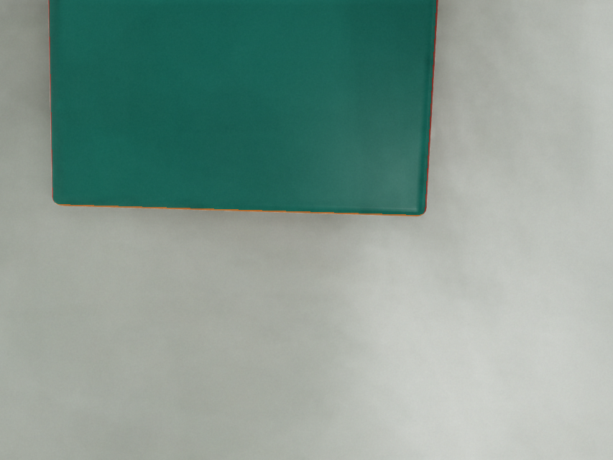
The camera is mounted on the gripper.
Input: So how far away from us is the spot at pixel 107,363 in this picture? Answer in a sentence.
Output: Seen from the camera, the spot at pixel 107,363 lies at a depth of 19.4 centimetres.
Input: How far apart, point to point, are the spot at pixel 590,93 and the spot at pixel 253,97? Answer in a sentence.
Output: A straight line from the spot at pixel 590,93 to the spot at pixel 253,97 would be 8.9 centimetres long.
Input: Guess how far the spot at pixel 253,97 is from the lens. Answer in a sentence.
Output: The spot at pixel 253,97 is at a depth of 12.7 centimetres.
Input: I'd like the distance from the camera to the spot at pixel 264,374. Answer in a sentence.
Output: The range from the camera to the spot at pixel 264,374 is 19.4 centimetres.
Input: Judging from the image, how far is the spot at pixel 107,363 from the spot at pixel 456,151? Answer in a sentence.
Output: A string stretched from the spot at pixel 107,363 to the spot at pixel 456,151 would measure 9.0 centimetres.
